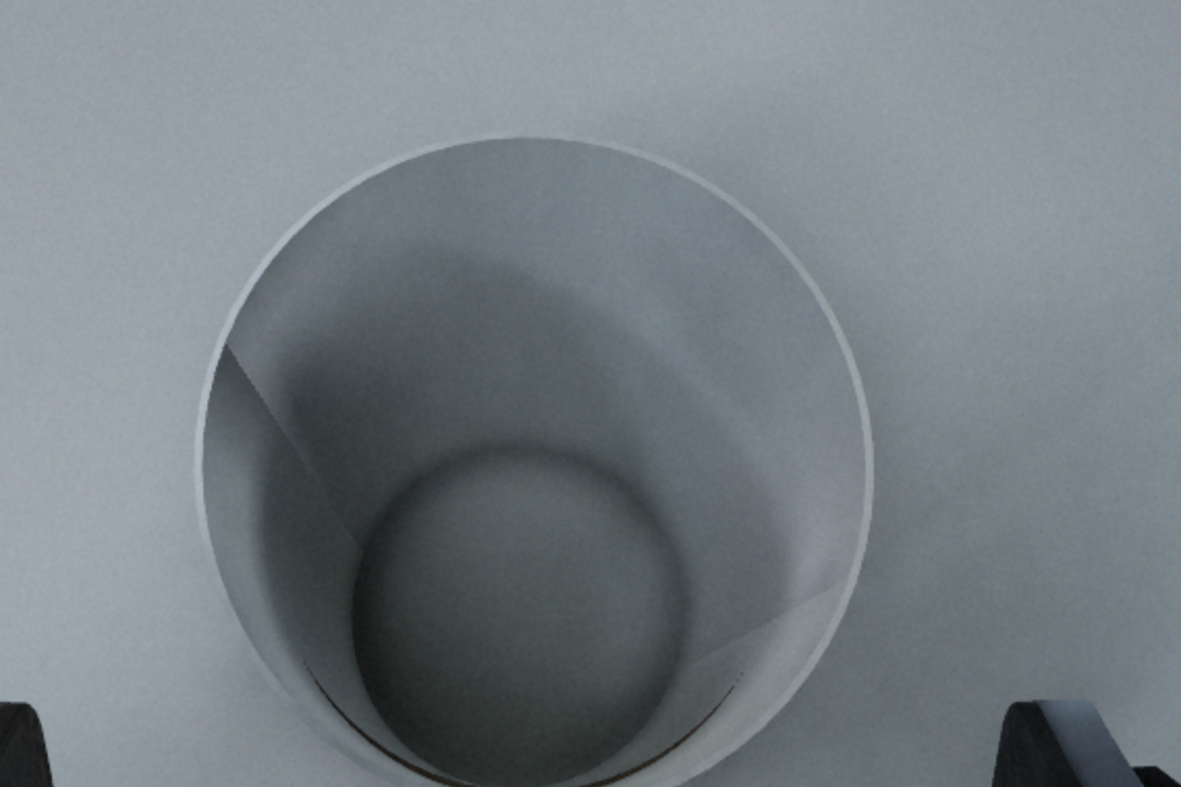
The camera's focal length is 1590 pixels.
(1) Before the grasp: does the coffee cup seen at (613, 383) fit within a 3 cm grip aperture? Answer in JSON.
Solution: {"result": false}
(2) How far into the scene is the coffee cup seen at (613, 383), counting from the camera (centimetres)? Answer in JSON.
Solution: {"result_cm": 23.2}
